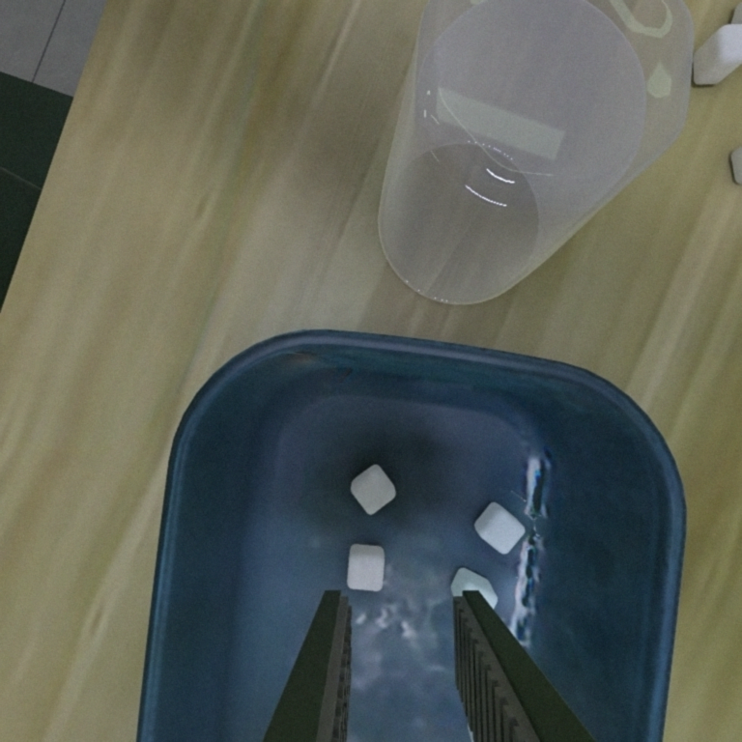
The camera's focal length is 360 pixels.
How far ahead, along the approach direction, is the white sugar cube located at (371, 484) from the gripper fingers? Something like 64 millimeters.
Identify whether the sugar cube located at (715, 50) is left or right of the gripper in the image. I'm going with right.
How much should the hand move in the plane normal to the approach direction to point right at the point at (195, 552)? In the gripper frame, pointing the fingers straight at the point at (195, 552) calls for a shift of 71 millimeters to the left and 12 millimeters up.
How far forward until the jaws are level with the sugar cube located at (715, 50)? 38 millimeters or so.
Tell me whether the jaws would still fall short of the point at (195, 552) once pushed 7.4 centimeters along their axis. no
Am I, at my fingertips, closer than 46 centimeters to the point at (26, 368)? yes
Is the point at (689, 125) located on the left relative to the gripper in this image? no
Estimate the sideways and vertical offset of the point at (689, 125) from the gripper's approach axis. Aligning the claw with the point at (689, 125) in the gripper's own frame takes 147 millimeters to the right and 201 millimeters up.
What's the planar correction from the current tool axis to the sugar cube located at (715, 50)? Move 146 millimeters to the right and 223 millimeters up.
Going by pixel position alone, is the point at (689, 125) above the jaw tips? Yes.
